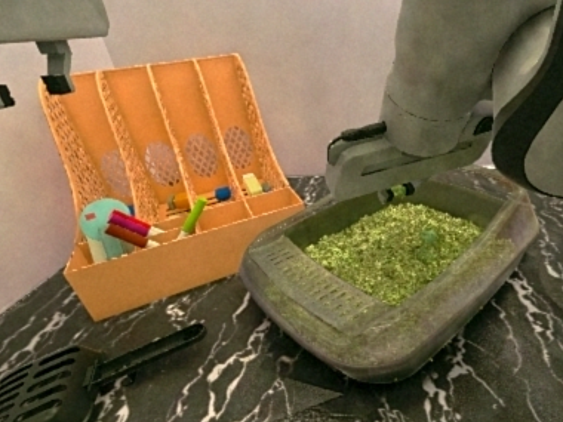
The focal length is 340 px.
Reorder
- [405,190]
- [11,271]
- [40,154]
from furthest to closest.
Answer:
[40,154]
[11,271]
[405,190]

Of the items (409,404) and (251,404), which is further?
(251,404)

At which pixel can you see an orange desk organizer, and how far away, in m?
(156, 273), 0.494 m

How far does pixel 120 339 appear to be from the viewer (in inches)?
18.07

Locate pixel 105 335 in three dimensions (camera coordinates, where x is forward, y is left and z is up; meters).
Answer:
(0.473, 0.205, -0.156)

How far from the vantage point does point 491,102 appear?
12.28 inches

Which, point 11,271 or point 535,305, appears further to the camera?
point 11,271

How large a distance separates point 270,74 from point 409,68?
0.536m

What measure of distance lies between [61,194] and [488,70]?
2.383 feet

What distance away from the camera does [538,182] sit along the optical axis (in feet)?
0.618

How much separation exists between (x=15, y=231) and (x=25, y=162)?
11.5 cm

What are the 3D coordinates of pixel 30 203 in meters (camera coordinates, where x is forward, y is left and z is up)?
(0.662, 0.393, 0.010)

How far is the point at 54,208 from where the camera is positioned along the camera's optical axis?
69.9 cm

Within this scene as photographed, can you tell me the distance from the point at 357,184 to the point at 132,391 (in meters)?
0.320

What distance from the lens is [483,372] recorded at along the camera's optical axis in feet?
0.953

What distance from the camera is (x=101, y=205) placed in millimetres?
543

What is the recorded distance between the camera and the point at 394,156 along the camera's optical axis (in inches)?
13.28

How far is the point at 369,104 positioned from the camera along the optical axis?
71.9cm
